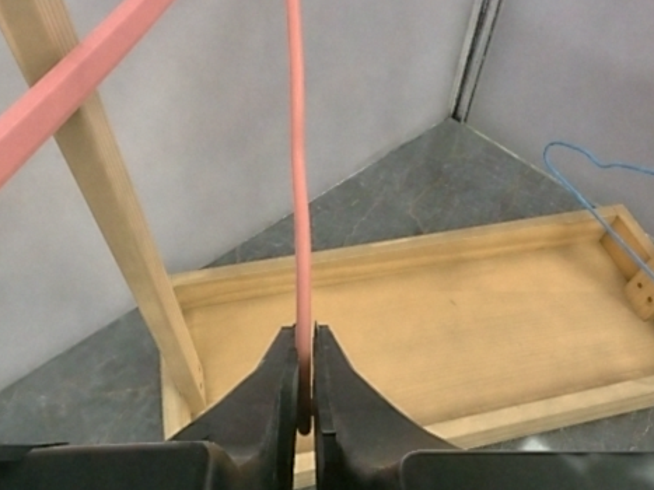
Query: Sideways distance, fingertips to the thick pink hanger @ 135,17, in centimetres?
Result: 7.6 centimetres to the left
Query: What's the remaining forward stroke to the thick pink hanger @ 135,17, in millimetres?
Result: 158 millimetres
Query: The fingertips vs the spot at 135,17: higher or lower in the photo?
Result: lower
